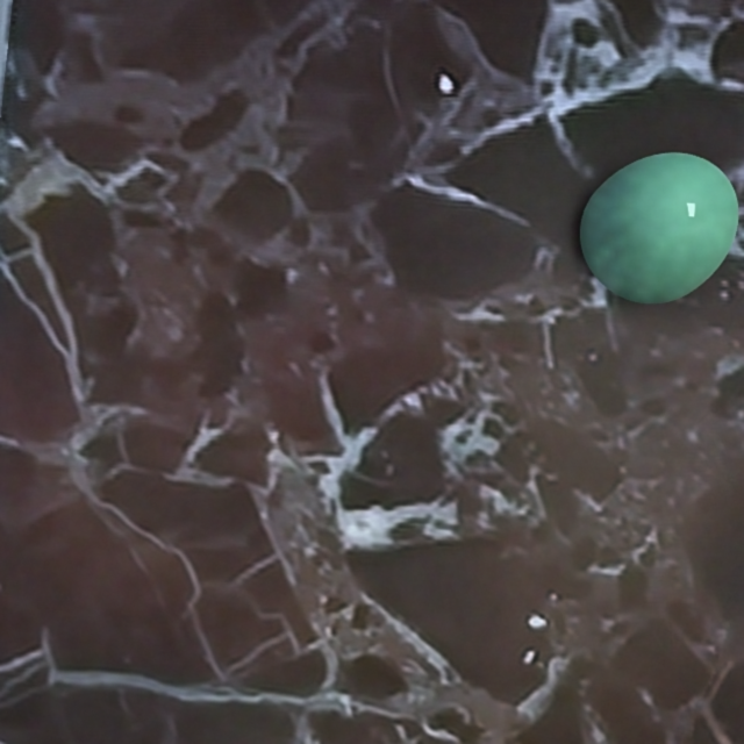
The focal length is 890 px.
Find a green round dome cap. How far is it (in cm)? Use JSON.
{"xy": [634, 230], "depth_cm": 34.6}
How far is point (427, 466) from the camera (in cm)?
38.1
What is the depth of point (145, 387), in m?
0.39
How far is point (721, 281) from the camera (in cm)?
38.7
